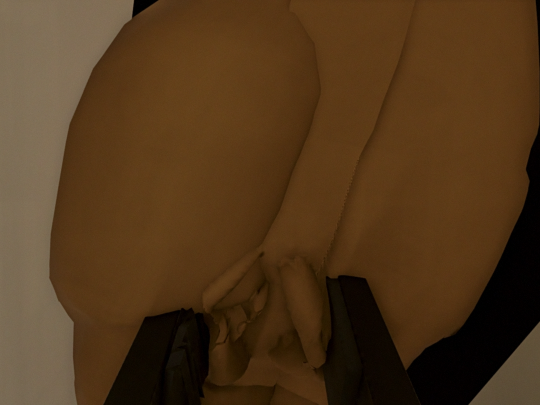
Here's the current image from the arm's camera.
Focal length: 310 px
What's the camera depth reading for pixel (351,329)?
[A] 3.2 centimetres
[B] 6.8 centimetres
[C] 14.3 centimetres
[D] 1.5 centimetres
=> [B]
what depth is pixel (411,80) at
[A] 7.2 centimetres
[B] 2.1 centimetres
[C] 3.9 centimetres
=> [A]
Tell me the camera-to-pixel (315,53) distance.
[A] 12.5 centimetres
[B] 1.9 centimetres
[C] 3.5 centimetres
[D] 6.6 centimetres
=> [D]
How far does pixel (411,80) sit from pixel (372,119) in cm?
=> 1.2 centimetres
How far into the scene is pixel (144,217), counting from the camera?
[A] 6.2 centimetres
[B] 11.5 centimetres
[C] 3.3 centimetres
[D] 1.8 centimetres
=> [A]
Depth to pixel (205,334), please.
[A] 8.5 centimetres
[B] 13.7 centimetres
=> [A]
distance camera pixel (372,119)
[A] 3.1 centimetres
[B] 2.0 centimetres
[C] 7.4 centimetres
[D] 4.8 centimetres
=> [C]
